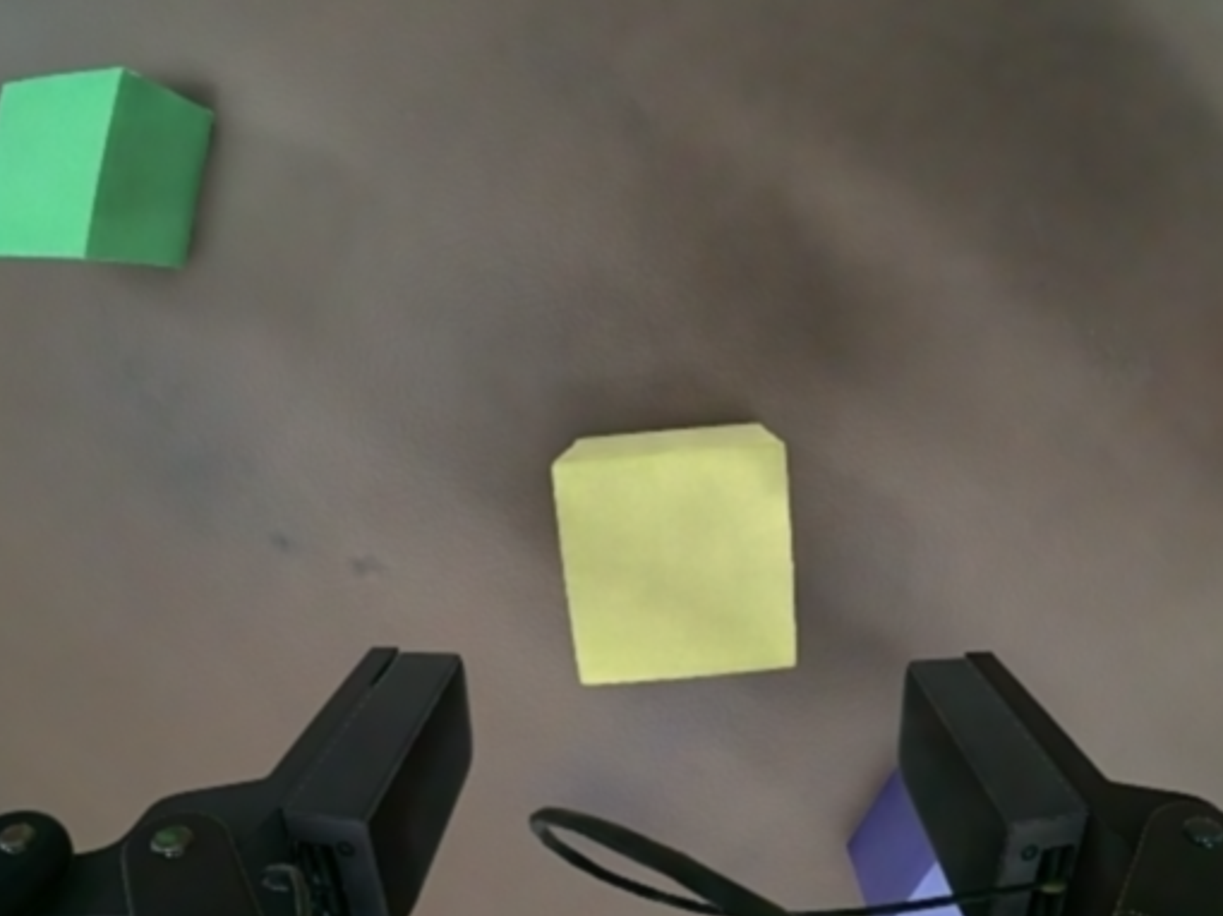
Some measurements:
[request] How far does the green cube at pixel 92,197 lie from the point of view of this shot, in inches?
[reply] Looks like 6.8 inches.
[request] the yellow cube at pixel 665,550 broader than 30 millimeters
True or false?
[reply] True
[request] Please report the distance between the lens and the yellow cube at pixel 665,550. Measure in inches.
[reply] 8.0 inches, roughly.
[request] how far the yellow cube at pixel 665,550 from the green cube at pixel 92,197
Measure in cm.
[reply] Looks like 20.3 centimeters.
